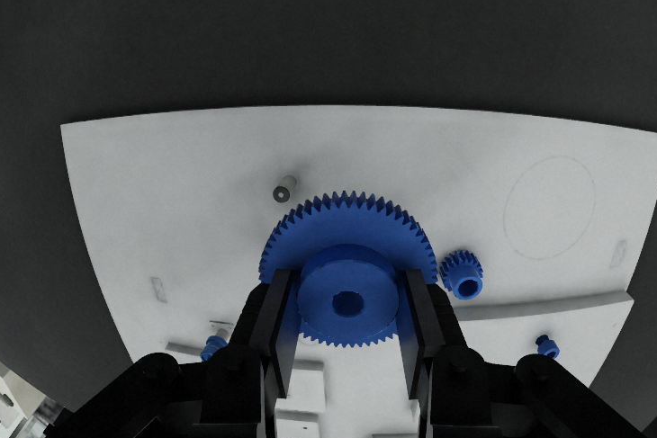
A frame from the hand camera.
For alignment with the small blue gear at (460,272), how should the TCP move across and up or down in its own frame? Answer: Right by 5.5 cm and down by 2.3 cm.
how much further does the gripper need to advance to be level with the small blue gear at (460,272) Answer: 5.0 cm.
